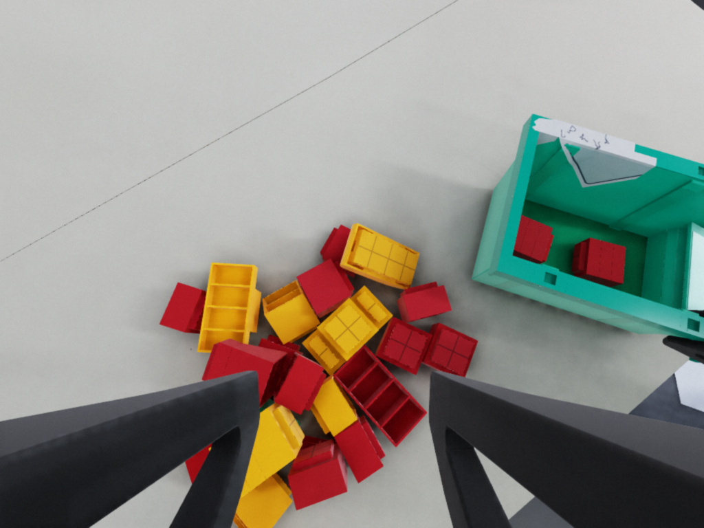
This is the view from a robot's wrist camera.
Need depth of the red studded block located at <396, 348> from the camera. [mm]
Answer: 244 mm
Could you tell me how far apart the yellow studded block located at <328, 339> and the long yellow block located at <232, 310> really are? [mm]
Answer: 74 mm
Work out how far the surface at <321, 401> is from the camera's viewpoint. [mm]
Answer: 227 mm
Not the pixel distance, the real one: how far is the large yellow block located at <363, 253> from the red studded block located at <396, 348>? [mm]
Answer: 73 mm
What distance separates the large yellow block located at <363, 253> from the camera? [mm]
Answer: 239 mm
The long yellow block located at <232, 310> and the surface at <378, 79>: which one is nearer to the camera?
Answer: the long yellow block located at <232, 310>
